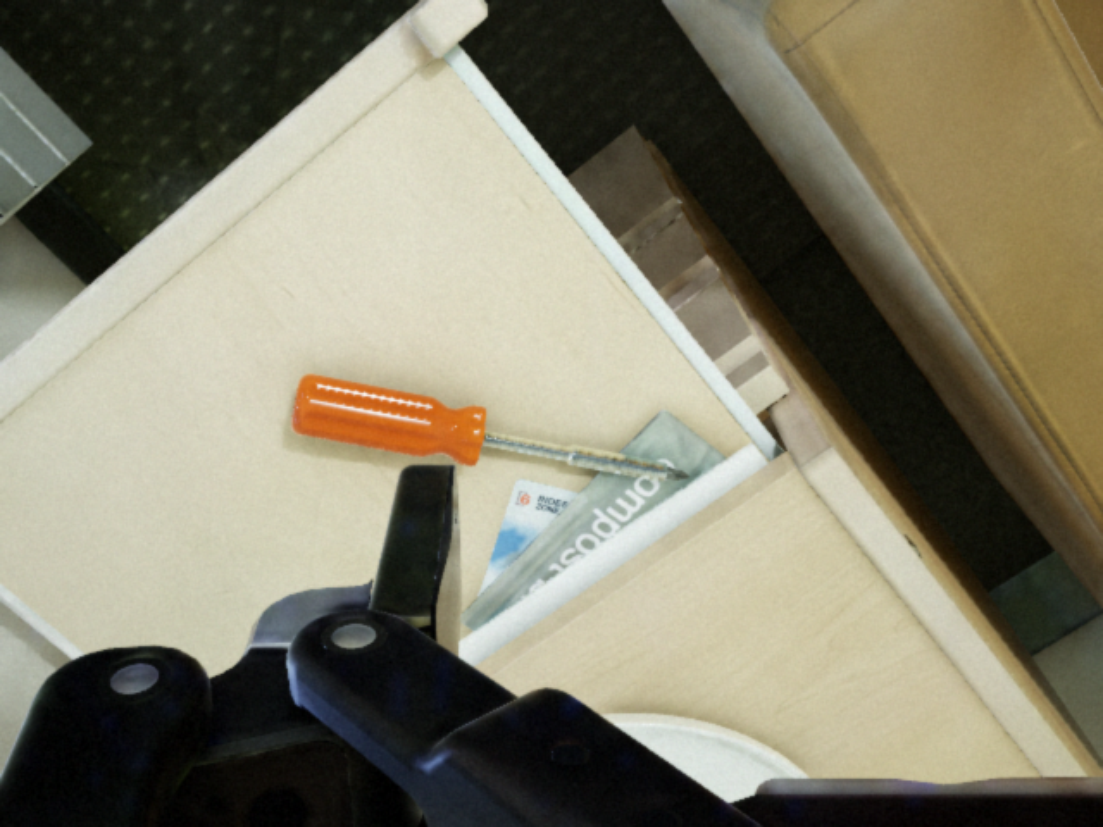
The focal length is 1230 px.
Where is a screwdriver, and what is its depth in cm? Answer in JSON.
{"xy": [447, 428], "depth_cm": 55.7}
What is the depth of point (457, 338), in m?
0.565
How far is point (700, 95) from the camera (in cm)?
120.4
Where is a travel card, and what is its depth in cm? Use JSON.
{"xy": [533, 505], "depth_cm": 60.2}
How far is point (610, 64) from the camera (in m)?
1.186
